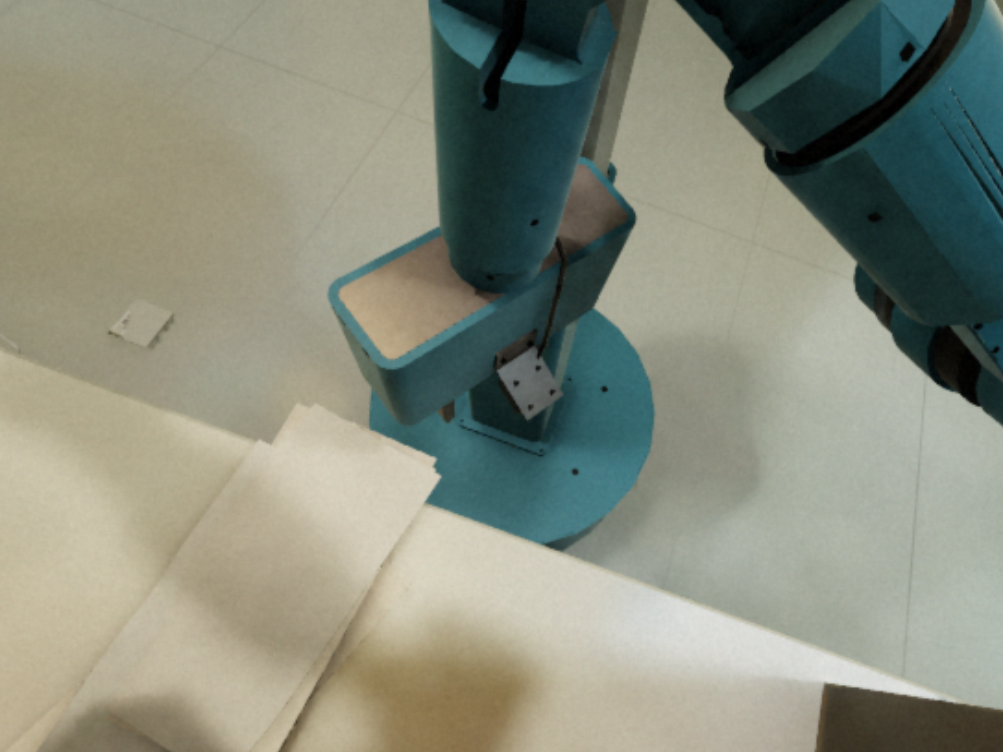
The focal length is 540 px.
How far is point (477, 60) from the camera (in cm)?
13.2
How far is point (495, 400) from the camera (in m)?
0.893
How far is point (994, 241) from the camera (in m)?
0.169
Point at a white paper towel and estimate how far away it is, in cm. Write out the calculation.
Position in the image: (289, 570)
Opposite edges: (200, 543), (334, 633)
Apparent span = sqrt((334 - 200)^2 + (633 - 543)^2) = 161 px
Physical span ≈ 10.2 cm
Distance from the camera = focal length * physical span / apparent span = 540 * 10.2 / 161 = 34.2 cm
